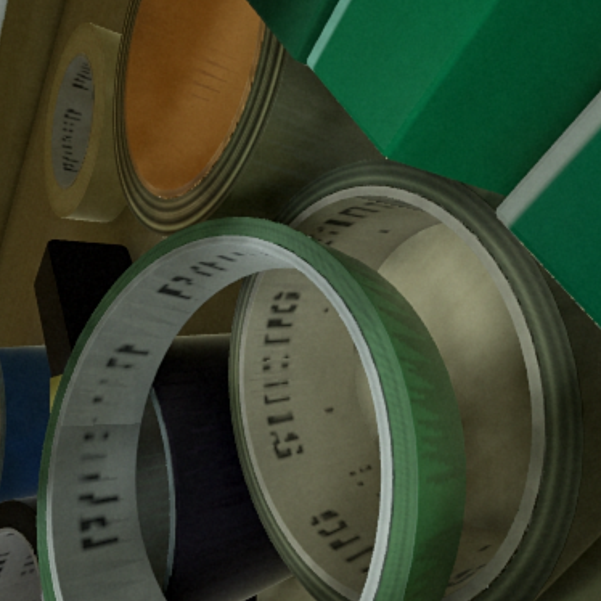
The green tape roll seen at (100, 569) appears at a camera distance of 11.6cm.
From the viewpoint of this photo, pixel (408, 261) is 13.8cm away.
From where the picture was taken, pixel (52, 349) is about 26.1cm away.
